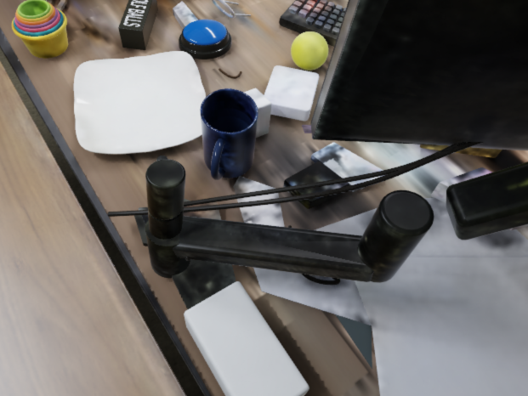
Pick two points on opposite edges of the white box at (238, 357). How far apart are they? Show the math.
Real size ≈ 7.7 cm
Endpoints: (213, 374), (274, 334)
Apparent size = √((274 - 213)² + (374 - 334)²) = 73 px
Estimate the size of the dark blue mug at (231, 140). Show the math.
Real size ≈ 12.4 cm
Endpoints: (227, 88), (234, 177)
Apparent size = √((234 - 227)² + (177 - 88)²) = 89 px
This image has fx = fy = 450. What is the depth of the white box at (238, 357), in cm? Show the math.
Depth = focal length · real size / apparent size = 450 · 7.7 / 73 = 47.5 cm
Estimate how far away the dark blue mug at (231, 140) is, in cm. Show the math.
Depth = focal length · real size / apparent size = 450 · 12.4 / 89 = 62.7 cm
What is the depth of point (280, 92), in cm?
72.1
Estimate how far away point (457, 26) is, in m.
0.37
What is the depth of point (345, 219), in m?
0.62
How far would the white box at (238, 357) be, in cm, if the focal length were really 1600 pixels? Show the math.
Depth = focal length · real size / apparent size = 1600 · 7.7 / 73 = 168.8 cm
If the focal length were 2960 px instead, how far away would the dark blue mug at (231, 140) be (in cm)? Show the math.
Depth = focal length · real size / apparent size = 2960 · 12.4 / 89 = 412.4 cm
